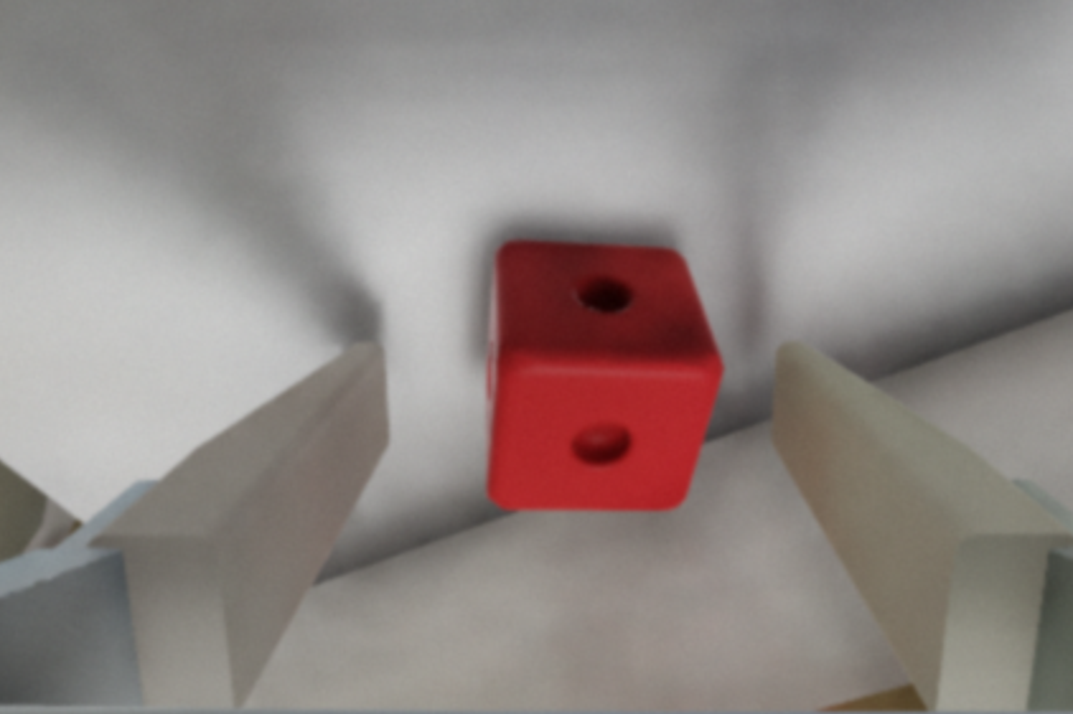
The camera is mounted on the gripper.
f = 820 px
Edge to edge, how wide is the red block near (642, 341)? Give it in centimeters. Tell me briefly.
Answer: To fit around the red block near (642, 341), the fingers should spread 3.4 centimetres.
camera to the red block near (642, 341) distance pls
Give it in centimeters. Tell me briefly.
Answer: In this image, the depth of the red block near (642, 341) is roughly 11.9 centimetres.
